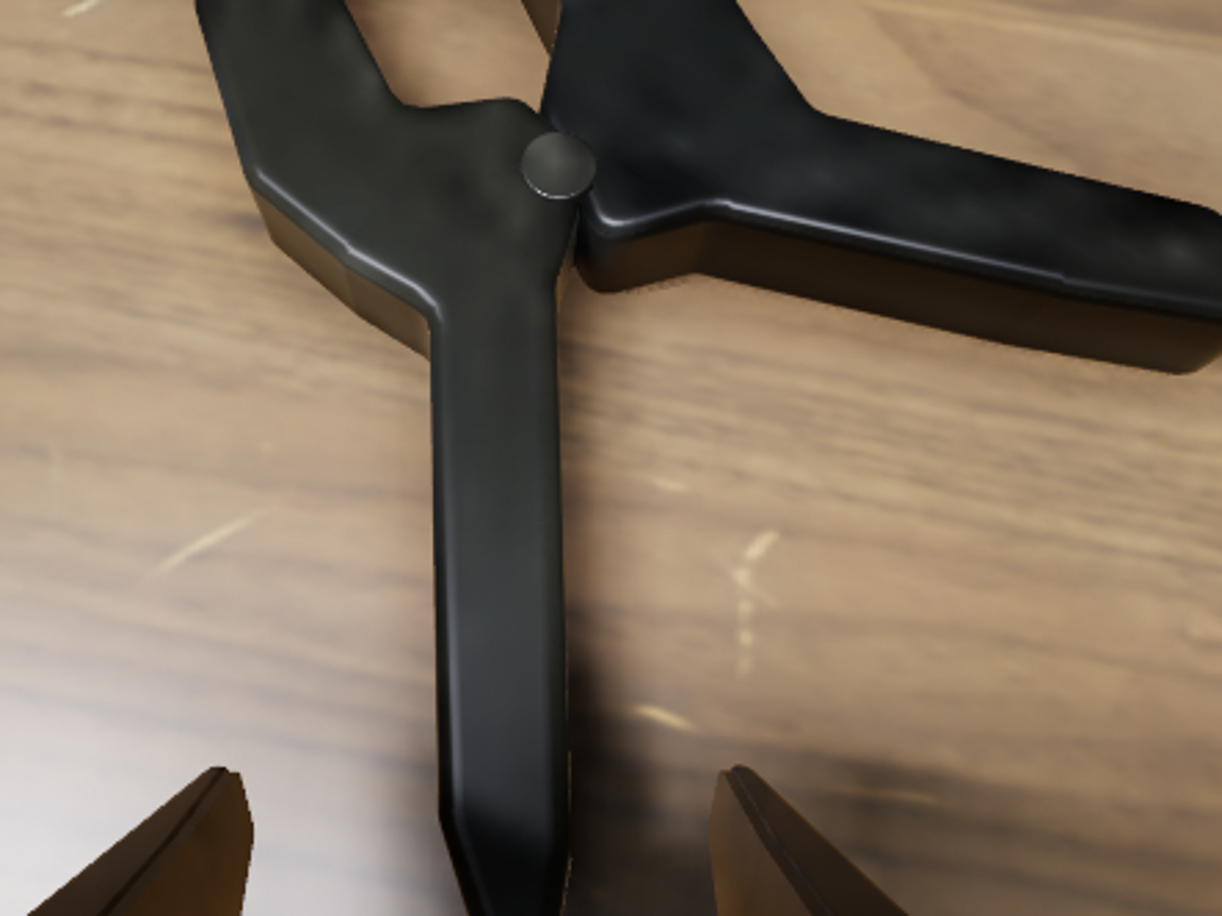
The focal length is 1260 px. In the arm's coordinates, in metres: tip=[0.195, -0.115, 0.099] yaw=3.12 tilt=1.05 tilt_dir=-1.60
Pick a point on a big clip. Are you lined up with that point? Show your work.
Big clip: pixel (1079, 266)
Going straight down, the gripper lands at: (484, 795)
Error right in the image ≈ 0.075 m
Error up in the image ≈ 0.063 m
Image right, in the arm's axes = (cos(yaw), sin(yaw)) = (cos(3.12), sin(3.12)) = (-1.000, 0.022)
Image up, in the arm's axes = (-sin(yaw), cos(yaw)) = (-0.022, -1.000)
Move = error right × image right + error up × image up = 0.075 × (-1.000, 0.022) + 0.063 × (-0.022, -1.000) = (-0.076, -0.061) m
Goal = tip + move = (0.195, -0.115) + (-0.076, -0.061) = (0.119, -0.176) m
Length of the move = √((-0.076)² + (-0.061)²) = 0.097 m
Lined up (within 0.02 m)? 0.097 ≥ 0.02, so no
